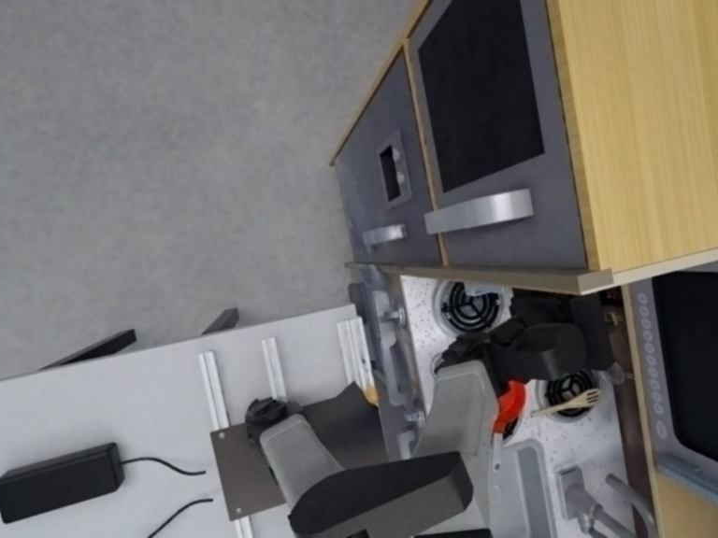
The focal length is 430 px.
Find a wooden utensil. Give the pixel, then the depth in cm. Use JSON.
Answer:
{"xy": [581, 398], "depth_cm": 77.7}

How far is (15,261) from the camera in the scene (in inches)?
45.82

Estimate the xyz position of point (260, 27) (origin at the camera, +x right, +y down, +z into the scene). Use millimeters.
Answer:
(-280, -694, 1264)

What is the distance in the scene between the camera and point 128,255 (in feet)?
3.977

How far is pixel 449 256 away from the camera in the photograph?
548mm

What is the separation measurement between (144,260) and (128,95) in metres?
0.443

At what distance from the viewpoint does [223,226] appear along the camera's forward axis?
125.6 centimetres

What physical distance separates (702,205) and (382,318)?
2.005 feet

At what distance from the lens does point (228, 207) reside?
1.258 m

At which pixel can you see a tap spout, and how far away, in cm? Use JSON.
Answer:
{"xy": [645, 512], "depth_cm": 60.7}

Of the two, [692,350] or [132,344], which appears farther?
[132,344]

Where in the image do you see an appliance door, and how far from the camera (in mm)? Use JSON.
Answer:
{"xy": [499, 111], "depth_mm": 372}

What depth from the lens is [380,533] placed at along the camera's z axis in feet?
0.904

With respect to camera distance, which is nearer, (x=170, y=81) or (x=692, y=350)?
(x=692, y=350)

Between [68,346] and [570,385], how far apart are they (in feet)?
4.022

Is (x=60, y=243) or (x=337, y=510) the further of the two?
(x=60, y=243)

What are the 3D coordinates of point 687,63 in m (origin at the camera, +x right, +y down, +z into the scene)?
(0.242, -0.151, 0.301)

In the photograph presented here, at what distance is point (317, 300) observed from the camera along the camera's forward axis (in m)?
1.310

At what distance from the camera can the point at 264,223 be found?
4.189 feet

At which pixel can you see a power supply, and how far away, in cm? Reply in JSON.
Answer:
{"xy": [43, 487], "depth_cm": 56.9}

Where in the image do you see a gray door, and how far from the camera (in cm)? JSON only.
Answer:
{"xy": [381, 217], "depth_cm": 83.2}

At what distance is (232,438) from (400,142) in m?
0.488
